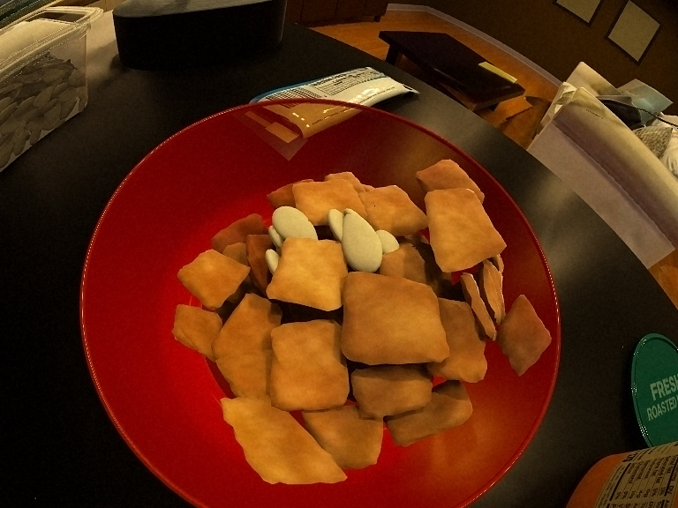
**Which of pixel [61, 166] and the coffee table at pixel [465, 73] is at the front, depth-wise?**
Pixel [61, 166] is closer.

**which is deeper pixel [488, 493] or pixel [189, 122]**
My answer is pixel [189, 122].

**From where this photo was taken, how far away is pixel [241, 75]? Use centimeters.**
Maybe 18.8 centimetres.

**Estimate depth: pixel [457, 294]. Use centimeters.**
I'd say 7.9 centimetres.

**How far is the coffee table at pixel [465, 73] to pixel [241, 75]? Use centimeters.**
About 188.1 centimetres, straight-line.

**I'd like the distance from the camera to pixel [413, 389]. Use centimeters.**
Roughly 6.7 centimetres.

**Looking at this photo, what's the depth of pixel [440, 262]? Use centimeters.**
Around 7.4 centimetres.

